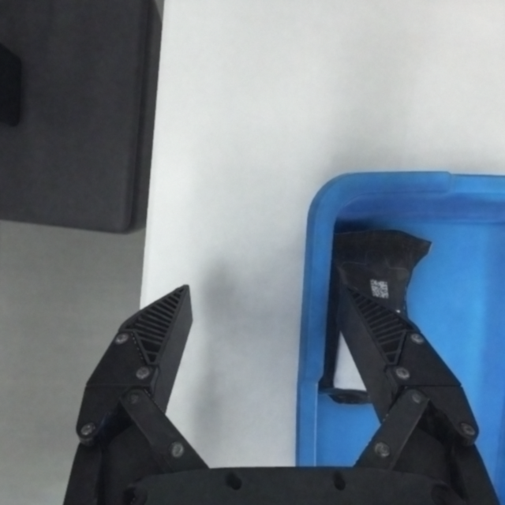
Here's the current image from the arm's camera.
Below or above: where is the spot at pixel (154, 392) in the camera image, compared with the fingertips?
below
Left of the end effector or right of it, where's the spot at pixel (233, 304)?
left
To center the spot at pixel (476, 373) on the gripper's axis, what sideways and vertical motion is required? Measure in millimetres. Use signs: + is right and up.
193, -109
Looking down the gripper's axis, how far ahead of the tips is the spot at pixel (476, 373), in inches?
1.2
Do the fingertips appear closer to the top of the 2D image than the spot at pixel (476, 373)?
yes
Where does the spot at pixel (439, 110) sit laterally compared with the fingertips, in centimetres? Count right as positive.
14.2
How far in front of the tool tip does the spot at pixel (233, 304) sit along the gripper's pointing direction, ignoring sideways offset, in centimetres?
3.6
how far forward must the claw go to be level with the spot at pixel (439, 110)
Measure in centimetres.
9.7
